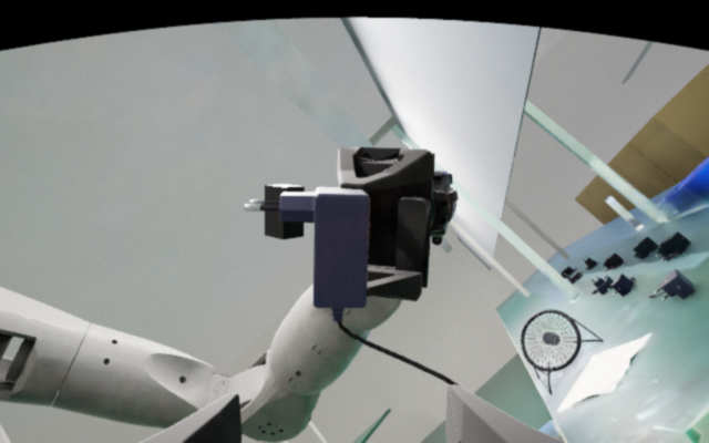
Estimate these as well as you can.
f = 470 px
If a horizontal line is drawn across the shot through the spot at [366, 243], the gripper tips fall below it.
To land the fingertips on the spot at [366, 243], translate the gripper 0.4 inches to the right, 0.3 inches up and 4.9 inches forward.
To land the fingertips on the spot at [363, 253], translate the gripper 0.3 inches to the right, 0.1 inches up and 4.9 inches forward.
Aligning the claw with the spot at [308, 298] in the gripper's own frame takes 2.1 inches to the left and 6.0 inches down.
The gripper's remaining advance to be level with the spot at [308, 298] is 16.4 inches.
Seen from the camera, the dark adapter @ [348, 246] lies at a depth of 9.4 inches.
